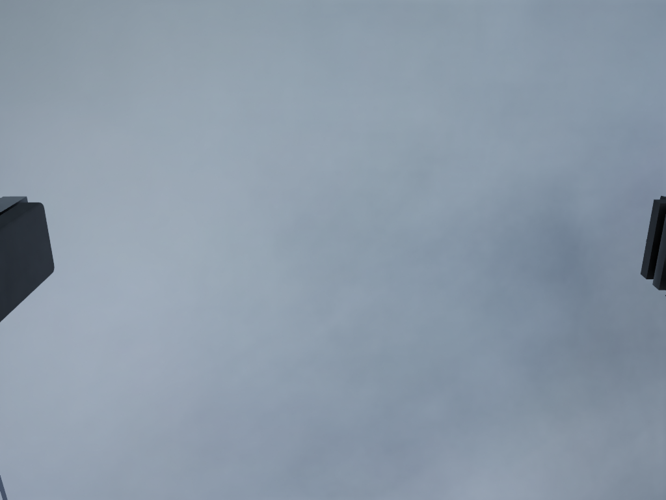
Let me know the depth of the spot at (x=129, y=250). Around 28.0 centimeters
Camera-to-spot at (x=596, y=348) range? Around 39.0 centimeters
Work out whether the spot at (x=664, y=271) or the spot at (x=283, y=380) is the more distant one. The spot at (x=283, y=380)
